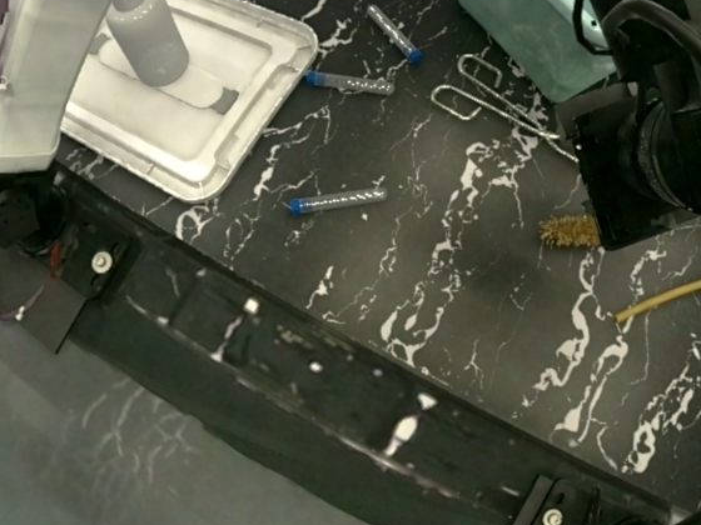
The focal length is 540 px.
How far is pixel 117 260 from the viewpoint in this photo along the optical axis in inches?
17.53

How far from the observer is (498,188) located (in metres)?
0.47

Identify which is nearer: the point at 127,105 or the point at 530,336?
the point at 530,336

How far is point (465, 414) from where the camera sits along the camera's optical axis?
0.42 meters

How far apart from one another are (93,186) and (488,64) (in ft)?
1.36

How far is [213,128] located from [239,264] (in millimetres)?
138

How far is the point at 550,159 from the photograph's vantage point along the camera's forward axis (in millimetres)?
480

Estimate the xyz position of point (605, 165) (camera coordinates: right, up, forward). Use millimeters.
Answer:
(153, 57, 293)

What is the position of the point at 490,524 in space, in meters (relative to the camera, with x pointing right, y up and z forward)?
(0.114, -0.216, 0.395)

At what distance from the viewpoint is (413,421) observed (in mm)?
422

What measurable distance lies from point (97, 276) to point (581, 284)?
43.5cm

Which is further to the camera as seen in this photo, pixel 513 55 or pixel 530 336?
pixel 513 55

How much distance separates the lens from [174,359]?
43.4 cm

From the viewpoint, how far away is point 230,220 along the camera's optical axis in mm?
467

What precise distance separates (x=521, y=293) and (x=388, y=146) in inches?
7.03

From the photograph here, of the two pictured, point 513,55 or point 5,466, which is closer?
point 5,466

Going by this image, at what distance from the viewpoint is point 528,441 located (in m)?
0.42
